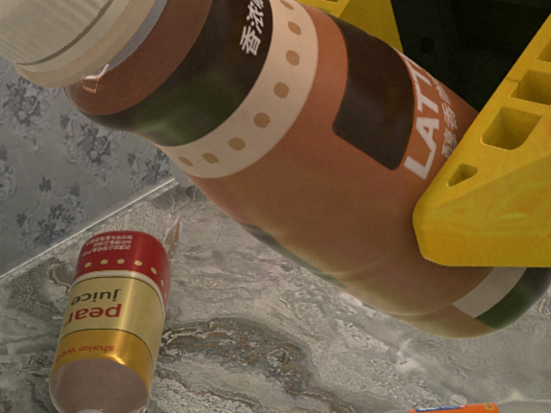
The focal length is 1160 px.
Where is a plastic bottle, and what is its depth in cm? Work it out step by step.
Location: (101, 350)
Edge pixels: (64, 315), (162, 333)
Apparent size = sqrt((162 - 64)**2 + (333 - 315)**2) = 100 px
Actual size ~ 6.6 cm
Depth = focal length * actual size / apparent size = 1160 * 6.6 / 100 = 76.6 cm
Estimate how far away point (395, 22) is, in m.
0.315
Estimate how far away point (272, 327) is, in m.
0.820
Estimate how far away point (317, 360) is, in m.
0.789
